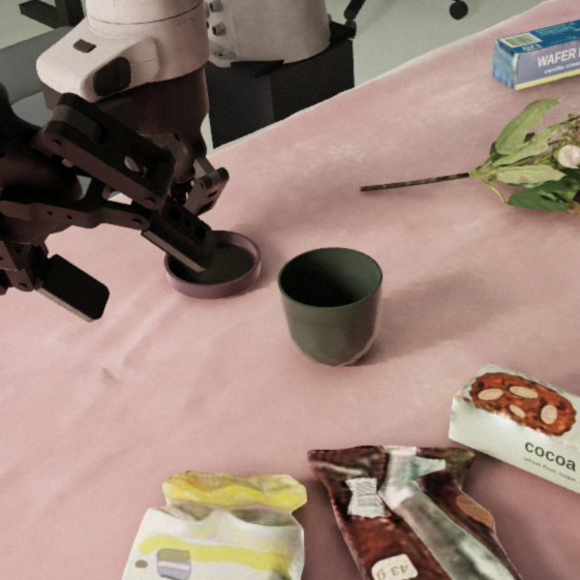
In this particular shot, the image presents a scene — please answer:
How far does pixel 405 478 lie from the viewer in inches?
24.54

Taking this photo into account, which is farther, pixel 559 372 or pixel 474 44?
pixel 474 44

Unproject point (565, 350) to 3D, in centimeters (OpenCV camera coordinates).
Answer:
(20.8, 4.6, 73.8)

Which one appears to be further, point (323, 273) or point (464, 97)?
point (464, 97)

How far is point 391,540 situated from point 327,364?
0.18 metres

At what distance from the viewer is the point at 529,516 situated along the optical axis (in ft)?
2.01

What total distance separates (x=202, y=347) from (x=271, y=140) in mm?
341

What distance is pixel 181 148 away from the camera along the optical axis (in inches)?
30.55

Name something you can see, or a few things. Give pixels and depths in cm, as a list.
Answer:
- dark cup (321, 302): 77.2 cm
- blue biscuit box (525, 66): 107.7 cm

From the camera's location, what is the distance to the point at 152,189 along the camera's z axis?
426 millimetres

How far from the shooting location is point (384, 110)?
42.52 inches

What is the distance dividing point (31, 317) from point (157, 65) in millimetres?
246

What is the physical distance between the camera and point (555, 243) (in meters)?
0.85

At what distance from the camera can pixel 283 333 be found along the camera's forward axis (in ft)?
2.56

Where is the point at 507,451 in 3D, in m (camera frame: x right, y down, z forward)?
(0.143, 0.106, 0.645)

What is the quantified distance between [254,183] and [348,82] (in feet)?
1.18

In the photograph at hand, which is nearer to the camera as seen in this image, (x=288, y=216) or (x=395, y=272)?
(x=395, y=272)

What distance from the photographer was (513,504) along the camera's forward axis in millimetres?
624
